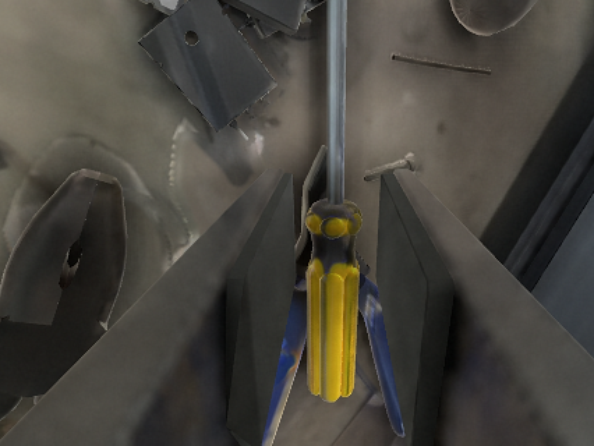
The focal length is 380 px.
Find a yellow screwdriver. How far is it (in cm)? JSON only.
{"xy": [339, 220], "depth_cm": 10.4}
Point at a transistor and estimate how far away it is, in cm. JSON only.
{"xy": [236, 77], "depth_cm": 9.4}
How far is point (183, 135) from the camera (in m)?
0.10
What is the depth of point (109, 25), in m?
0.09
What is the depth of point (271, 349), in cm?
6.3
